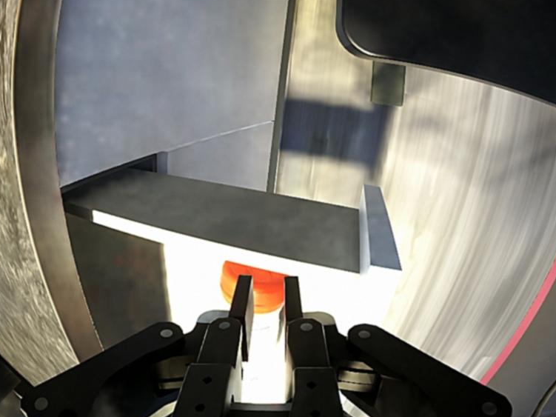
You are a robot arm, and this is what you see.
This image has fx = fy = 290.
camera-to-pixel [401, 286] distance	104.5 cm
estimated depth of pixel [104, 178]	30.4 cm
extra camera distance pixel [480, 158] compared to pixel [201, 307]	42.4 cm
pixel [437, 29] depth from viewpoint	13.8 cm
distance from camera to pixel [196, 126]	40.4 cm
